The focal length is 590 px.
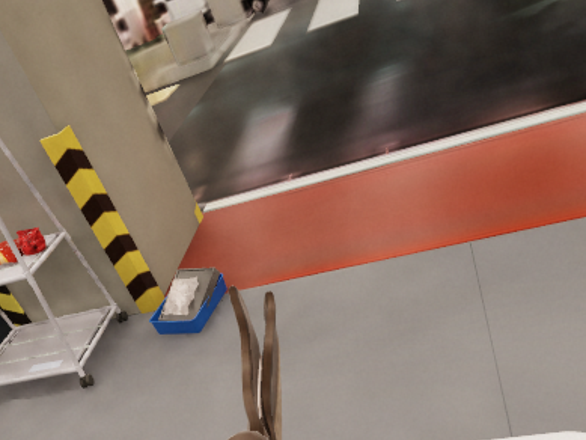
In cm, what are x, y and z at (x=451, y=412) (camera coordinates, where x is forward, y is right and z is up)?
(146.0, 39.2, -48.4)

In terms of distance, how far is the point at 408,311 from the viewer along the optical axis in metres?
1.855

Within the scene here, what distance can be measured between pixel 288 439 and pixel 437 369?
1.467 feet

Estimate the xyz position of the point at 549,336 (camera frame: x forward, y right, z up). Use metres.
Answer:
(1.582, 0.671, -0.315)

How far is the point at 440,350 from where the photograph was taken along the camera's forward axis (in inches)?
65.40

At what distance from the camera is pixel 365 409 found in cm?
155.4

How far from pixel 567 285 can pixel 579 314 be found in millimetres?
131

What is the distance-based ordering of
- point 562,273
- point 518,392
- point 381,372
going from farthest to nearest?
point 562,273
point 381,372
point 518,392

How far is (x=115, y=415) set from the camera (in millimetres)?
1861

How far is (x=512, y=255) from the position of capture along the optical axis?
6.352ft

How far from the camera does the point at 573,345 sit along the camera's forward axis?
153.0 cm

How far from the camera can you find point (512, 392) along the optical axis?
4.780 ft

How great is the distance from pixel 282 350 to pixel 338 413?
0.366 metres

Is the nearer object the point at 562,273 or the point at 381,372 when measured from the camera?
the point at 381,372

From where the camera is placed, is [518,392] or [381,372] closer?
[518,392]

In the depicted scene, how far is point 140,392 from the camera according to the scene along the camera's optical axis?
192.3 cm

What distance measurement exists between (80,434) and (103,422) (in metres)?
0.082
